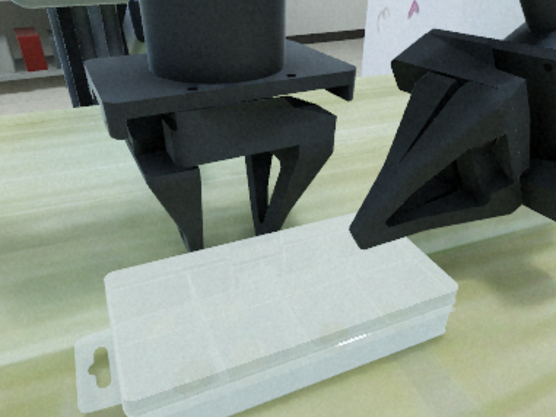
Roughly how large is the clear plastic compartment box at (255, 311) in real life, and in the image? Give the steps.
True size: about 15.2 cm
Edges: (76, 380), (418, 249)
Size in pixels = sqrt((418 - 76)^2 + (380 - 249)^2) = 366 px
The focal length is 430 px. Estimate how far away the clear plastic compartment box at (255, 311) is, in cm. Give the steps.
Distance = focal length * true size / size in pixels = 430 * 15.2 / 366 = 17.9 cm
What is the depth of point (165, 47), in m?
0.156
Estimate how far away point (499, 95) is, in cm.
16.3
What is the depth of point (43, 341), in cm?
18.8
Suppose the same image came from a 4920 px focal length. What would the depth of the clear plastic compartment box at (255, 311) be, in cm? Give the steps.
Distance = focal length * true size / size in pixels = 4920 * 15.2 / 366 = 204.3 cm
